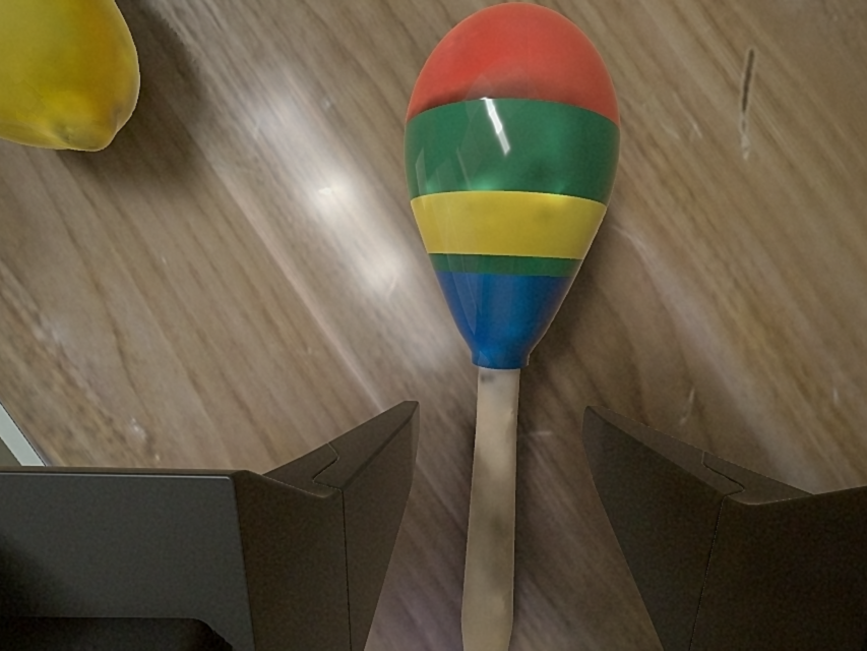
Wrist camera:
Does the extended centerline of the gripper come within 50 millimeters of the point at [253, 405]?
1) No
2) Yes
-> 1
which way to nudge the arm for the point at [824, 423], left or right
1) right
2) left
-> 1
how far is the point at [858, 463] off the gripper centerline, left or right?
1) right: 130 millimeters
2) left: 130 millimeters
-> 1
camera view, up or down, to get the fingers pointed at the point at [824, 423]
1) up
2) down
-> 2
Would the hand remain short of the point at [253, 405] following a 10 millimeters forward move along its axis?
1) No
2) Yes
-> 2
